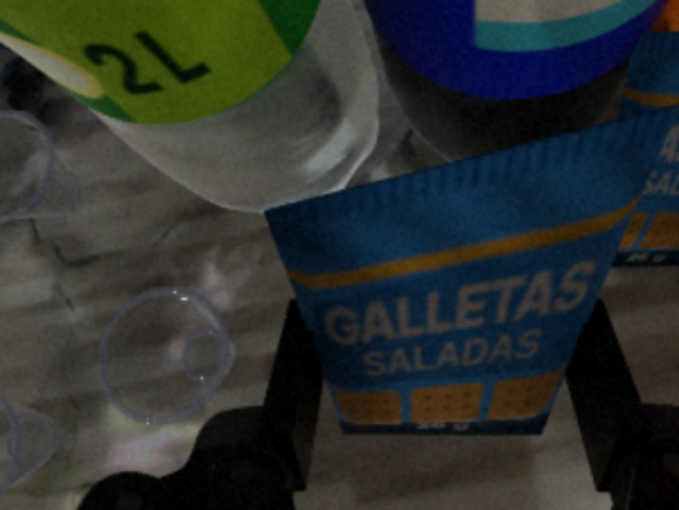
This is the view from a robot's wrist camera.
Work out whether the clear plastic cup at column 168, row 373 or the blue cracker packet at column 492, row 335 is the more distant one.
The clear plastic cup.
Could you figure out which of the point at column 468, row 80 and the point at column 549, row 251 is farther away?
The point at column 468, row 80.
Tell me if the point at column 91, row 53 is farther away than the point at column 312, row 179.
No.
